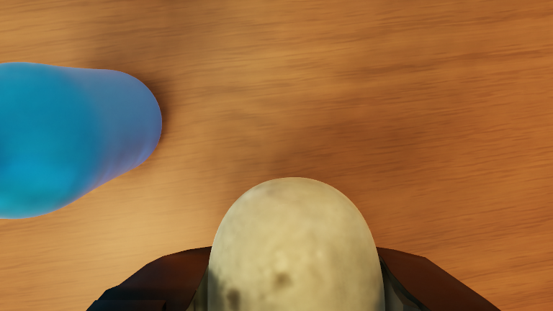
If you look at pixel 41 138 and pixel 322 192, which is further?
pixel 322 192

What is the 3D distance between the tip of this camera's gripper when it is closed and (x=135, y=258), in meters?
0.066

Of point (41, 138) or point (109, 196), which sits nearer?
point (41, 138)

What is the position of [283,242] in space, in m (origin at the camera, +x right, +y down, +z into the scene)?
(0.001, 0.017, 0.101)

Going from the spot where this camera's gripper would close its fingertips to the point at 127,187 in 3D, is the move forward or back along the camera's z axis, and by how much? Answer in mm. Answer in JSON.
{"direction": "forward", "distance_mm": 37}

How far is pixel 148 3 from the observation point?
15.8cm

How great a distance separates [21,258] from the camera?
0.170 metres

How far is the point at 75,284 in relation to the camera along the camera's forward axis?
0.560ft

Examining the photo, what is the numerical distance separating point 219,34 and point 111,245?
7.9cm

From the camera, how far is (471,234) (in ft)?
0.553

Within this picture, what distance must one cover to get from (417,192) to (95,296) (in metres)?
0.115

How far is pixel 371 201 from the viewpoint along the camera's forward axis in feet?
0.548

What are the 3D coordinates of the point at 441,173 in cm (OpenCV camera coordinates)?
(5.4, 0.6, 16.6)

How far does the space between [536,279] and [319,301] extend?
107 mm

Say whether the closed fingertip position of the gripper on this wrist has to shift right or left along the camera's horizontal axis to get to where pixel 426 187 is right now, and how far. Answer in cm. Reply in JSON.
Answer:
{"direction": "right", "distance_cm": 4.5}

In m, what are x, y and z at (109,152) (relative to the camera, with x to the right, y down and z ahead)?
(-0.037, -0.001, 0.110)

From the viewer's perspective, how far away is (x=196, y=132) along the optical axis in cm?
16.4

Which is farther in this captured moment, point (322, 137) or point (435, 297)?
point (322, 137)

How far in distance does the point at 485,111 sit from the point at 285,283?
0.099 metres

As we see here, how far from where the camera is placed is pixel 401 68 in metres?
0.161

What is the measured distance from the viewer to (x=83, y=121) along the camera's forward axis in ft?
0.323

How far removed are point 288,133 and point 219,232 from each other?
61mm

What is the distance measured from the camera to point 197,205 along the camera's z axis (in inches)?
6.58

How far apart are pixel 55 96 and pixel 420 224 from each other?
0.398ft

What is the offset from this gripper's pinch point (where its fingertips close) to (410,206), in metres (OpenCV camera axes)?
(0.040, -0.018, 0.038)

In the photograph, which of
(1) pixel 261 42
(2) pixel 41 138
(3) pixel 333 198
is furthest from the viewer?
(1) pixel 261 42

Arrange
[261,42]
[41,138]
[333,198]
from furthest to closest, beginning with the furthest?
[261,42]
[333,198]
[41,138]
